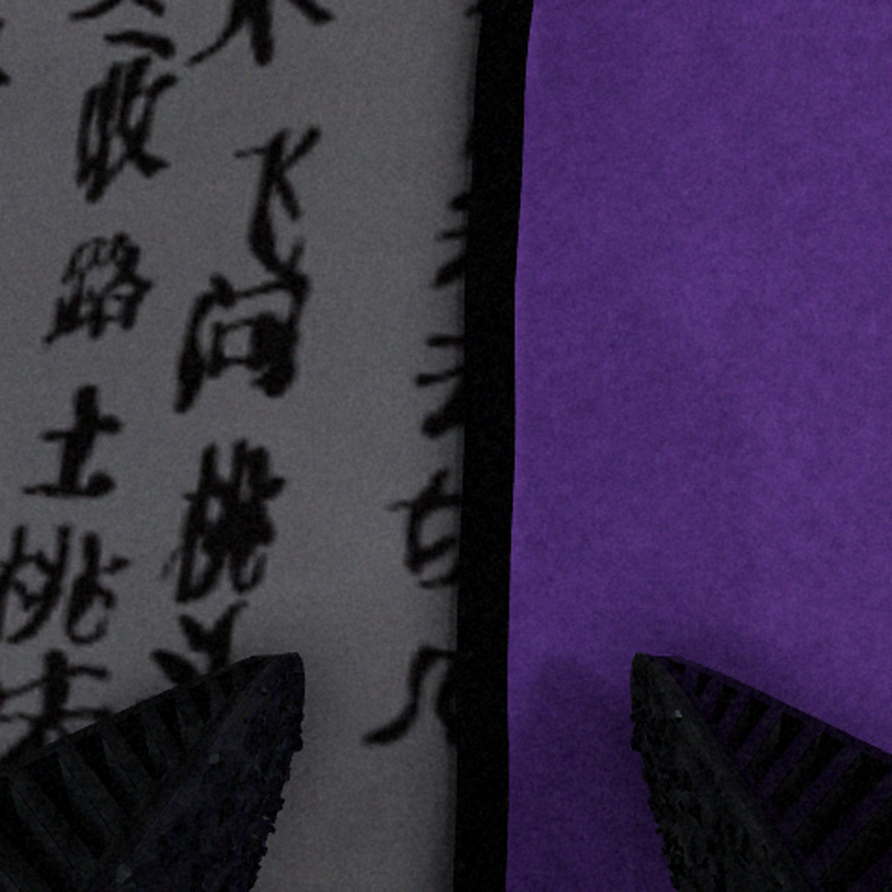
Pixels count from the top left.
Measured against the claw, the point at (x=550, y=389) lies right.
In the wrist camera image, the vertical offset of the point at (x=550, y=389) from the gripper's pointing line is 26 mm up.
The sideways correction needed to align the end effector with the point at (x=10, y=23) is 71 mm left.
